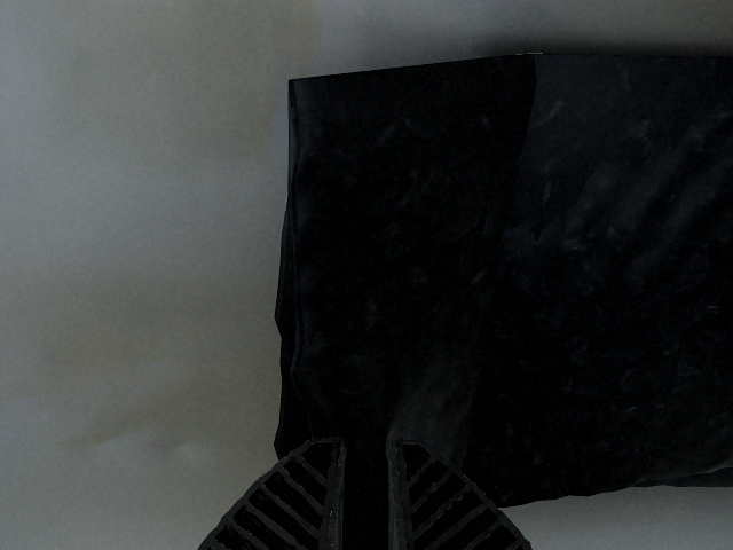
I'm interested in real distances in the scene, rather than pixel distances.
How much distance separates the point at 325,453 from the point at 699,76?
104mm

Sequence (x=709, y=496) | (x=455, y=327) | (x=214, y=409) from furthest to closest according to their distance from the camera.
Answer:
(x=709, y=496) → (x=214, y=409) → (x=455, y=327)

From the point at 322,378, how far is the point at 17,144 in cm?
8.3

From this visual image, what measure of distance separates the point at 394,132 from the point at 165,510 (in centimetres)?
16.0

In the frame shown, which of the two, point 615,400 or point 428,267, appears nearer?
point 428,267

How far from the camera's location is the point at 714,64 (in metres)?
0.12

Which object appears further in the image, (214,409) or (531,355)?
(214,409)

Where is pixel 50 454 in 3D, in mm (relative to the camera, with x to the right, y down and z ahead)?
(-96, 54, 184)

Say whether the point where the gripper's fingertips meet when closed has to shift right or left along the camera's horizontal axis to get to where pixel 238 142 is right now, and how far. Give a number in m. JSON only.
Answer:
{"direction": "left", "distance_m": 0.028}

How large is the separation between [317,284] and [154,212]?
5.6cm

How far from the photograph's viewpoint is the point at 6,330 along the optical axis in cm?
15.9

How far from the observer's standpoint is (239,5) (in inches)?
4.61

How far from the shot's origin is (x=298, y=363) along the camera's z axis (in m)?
0.11

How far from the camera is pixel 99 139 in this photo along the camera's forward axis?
0.428 ft

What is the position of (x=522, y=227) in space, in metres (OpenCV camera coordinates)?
(0.034, -0.010, 0.133)

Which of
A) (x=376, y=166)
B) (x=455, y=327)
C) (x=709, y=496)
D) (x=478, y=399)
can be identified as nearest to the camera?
(x=376, y=166)

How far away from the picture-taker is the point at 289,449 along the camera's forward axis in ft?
0.43

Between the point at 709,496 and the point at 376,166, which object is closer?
the point at 376,166

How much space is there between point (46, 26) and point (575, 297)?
126 millimetres

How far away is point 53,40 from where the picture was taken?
118mm

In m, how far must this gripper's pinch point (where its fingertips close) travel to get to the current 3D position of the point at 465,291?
0.05

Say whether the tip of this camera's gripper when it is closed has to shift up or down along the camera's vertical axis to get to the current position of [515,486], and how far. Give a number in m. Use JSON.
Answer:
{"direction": "down", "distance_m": 0.021}

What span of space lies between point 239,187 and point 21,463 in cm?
11.8

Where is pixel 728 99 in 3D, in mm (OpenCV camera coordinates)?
(73, -36, 123)

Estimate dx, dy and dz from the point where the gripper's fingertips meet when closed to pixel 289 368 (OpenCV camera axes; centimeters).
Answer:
(-1.5, -2.3, -0.3)

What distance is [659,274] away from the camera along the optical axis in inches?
5.69

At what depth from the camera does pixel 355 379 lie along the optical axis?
11.9 cm
